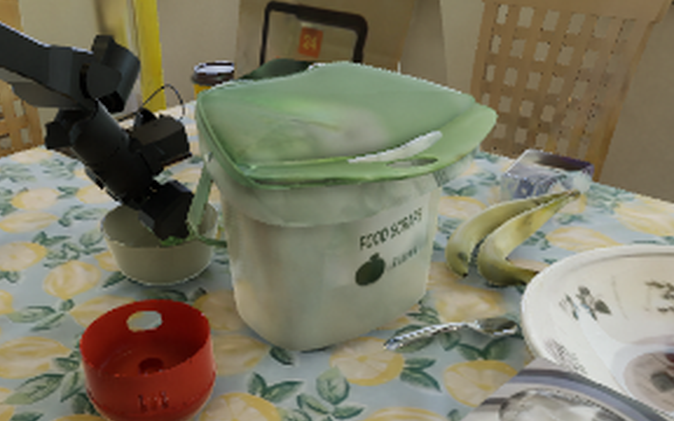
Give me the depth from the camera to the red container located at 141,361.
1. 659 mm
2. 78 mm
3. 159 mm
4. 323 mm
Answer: 1. 659 mm
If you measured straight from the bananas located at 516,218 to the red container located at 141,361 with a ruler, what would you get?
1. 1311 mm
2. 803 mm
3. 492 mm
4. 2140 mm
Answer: 3. 492 mm
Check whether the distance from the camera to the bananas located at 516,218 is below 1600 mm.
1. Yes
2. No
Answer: 1. Yes
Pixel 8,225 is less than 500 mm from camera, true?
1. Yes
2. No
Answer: 2. No
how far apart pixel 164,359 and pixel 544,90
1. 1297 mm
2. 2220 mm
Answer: 1. 1297 mm
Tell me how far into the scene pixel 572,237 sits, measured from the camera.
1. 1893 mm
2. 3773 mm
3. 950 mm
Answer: 3. 950 mm
